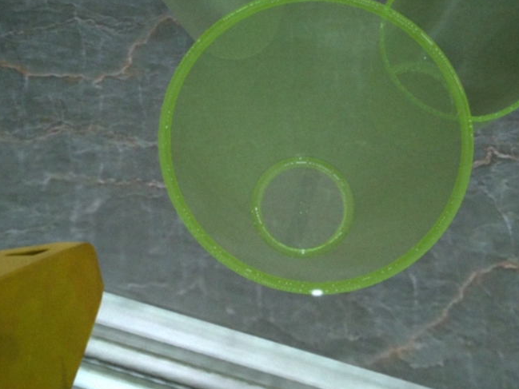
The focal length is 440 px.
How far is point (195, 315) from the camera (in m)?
0.245
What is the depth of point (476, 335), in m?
0.247
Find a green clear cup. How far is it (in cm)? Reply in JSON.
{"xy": [303, 101], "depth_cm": 18.7}
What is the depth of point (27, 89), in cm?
26.2
